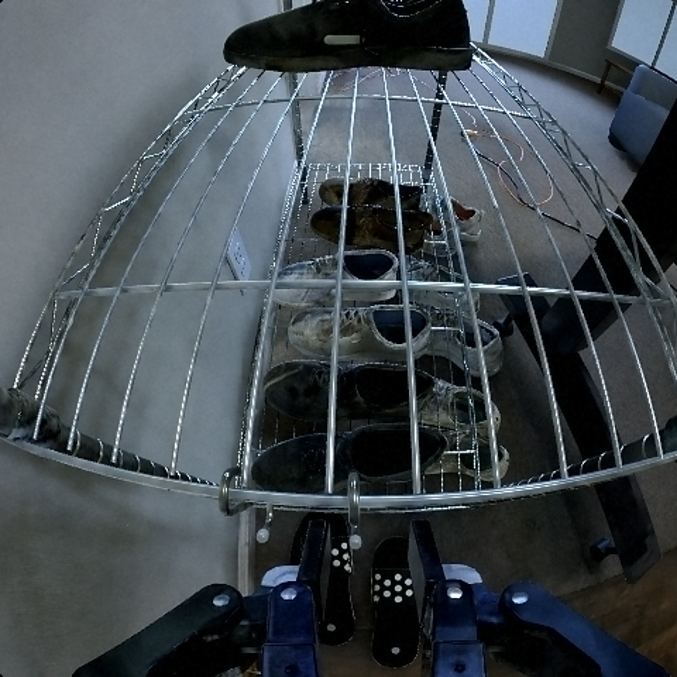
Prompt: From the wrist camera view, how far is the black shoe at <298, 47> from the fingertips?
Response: 17.6 inches.

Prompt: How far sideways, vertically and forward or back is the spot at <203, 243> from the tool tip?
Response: Left 9.1 inches; up 7.7 inches; forward 13.0 inches.

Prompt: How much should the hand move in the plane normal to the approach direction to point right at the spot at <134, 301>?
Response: Left 8.9 inches; up 4.2 inches.

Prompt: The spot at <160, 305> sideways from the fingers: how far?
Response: Left 9.0 inches.

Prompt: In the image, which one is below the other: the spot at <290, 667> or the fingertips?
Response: The spot at <290, 667>.

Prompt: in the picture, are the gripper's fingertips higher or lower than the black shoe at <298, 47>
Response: Lower.

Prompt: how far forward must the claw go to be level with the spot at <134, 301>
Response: 6.6 inches.

